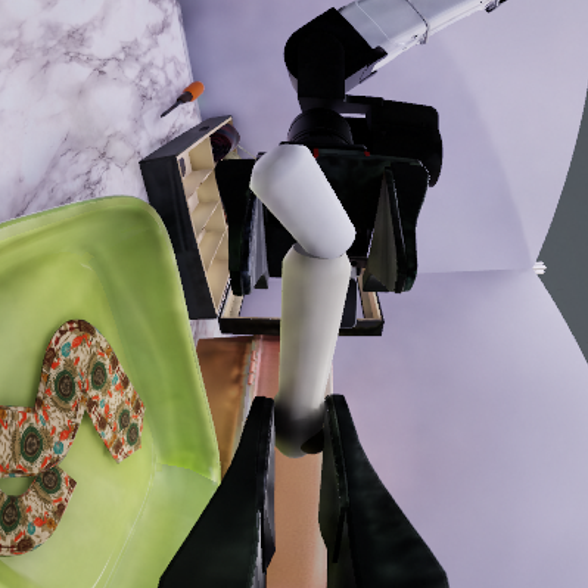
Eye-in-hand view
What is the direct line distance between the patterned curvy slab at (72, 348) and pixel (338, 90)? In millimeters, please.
285 mm

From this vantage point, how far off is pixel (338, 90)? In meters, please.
0.219 m

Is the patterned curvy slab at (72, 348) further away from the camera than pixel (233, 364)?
No

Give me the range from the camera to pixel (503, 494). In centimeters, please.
47.6 cm

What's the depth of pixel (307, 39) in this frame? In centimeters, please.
20.4 cm

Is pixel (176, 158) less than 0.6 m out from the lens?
Yes

